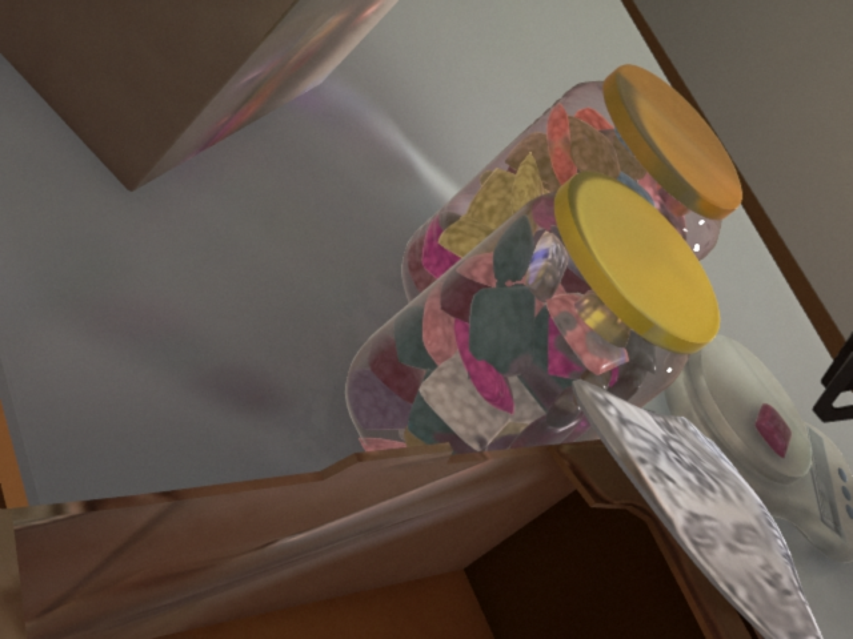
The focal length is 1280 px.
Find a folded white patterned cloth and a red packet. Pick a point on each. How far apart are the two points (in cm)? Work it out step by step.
Folded white patterned cloth: pixel (752, 557), depth: about 59.8 cm
Red packet: pixel (780, 433), depth: about 101.8 cm
Gap across the image: about 13.1 cm
Depth gap = 101.8 - 59.8 = 42.0 cm
Distance = sqrt(gap across the image^2 + depth gap^2) = sqrt(13.1^2 + 42.0^2) = 44.0 cm
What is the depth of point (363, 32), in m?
0.90
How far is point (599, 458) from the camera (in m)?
0.61
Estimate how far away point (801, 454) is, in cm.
105.3
